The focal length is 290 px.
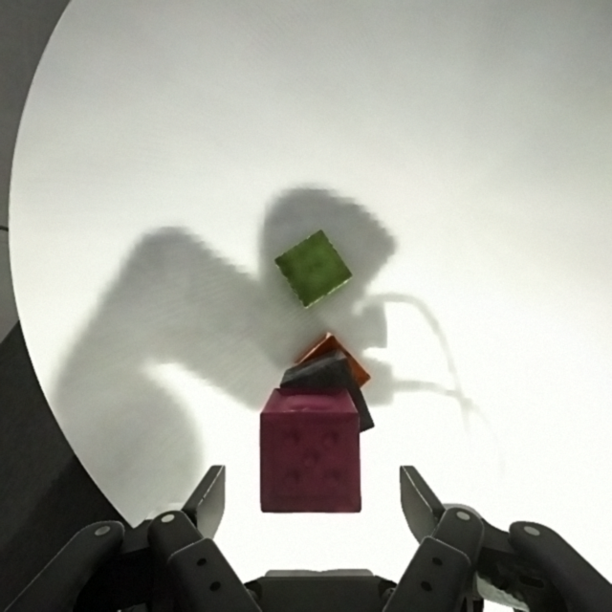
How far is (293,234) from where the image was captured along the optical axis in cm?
32.1

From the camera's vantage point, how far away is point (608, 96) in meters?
0.327

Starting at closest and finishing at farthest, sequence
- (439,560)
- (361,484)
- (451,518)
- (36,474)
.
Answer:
(439,560) → (451,518) → (361,484) → (36,474)

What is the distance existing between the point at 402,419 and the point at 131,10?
562mm

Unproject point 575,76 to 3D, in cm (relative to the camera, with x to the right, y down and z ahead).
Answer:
(30.9, -26.4, 32.8)

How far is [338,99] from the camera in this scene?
32.8cm

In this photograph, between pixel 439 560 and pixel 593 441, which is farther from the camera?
pixel 593 441

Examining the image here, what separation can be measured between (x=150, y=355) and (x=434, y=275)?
1.075 feet

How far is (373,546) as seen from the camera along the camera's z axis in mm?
307

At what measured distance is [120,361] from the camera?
1.038 ft

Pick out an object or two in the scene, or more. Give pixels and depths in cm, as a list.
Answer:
- grey toy block [325,372]: 20.9 cm
- pink toy block [301,480]: 15.7 cm
- green toy block [318,268]: 26.9 cm

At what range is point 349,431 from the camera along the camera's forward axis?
0.155 m

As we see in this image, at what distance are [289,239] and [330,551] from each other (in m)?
0.341

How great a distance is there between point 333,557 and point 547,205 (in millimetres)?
454

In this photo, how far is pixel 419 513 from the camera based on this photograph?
0.113m

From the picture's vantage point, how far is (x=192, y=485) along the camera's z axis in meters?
0.310

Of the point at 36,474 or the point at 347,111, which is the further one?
the point at 36,474

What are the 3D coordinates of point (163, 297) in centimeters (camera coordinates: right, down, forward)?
(-16.0, -0.9, 31.9)
